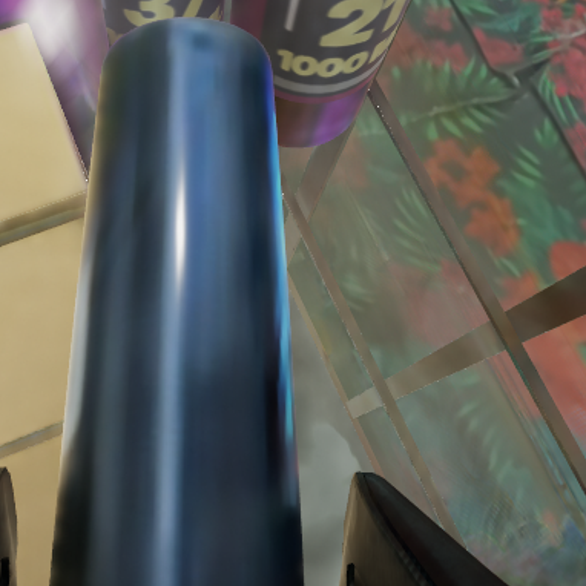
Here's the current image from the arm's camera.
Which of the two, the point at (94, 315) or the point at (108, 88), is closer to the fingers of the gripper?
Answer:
the point at (94, 315)
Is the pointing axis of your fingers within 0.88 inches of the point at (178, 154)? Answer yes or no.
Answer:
no
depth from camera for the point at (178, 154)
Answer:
3.6 inches
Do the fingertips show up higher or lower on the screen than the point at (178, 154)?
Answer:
lower
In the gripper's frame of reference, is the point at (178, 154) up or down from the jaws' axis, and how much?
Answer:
up by 1.8 inches
